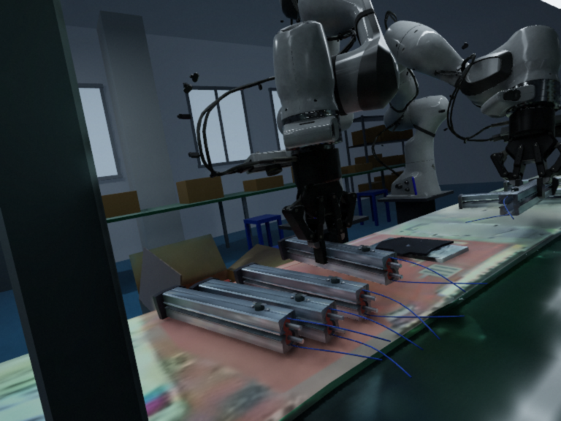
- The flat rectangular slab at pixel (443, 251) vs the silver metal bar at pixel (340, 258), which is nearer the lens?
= silver metal bar
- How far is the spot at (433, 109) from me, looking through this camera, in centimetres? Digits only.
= 121.2
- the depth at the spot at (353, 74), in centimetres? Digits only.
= 49.1
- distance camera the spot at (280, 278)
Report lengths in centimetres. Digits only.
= 46.6
